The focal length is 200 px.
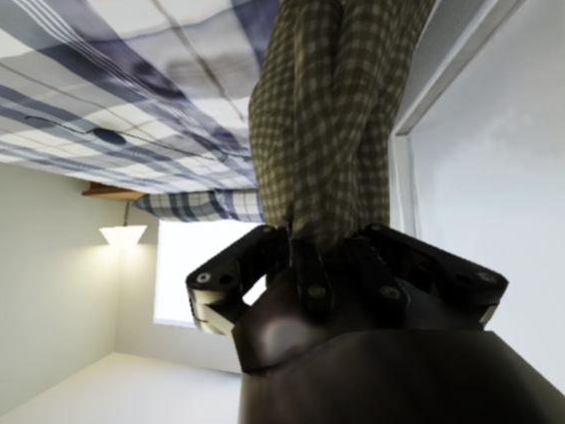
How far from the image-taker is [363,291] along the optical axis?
0.083m

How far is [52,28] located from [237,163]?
1.963 ft

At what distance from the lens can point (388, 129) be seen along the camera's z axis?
152 millimetres

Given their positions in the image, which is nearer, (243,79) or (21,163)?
(243,79)

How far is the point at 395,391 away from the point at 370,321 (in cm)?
4.0

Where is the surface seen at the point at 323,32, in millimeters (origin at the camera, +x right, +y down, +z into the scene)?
(18, -87, 97)

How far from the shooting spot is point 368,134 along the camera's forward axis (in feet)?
0.466

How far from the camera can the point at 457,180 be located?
2.994 ft

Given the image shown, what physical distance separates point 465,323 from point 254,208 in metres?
1.140

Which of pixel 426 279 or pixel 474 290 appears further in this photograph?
pixel 426 279

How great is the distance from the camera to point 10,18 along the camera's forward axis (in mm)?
219

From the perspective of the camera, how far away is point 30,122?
443mm

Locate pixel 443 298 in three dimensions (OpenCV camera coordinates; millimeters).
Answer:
(64, 35, 89)

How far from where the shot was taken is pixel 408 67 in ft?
0.487

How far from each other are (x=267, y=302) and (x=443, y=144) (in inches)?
48.07

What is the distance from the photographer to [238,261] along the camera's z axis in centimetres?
9.6

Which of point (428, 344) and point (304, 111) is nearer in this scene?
point (428, 344)
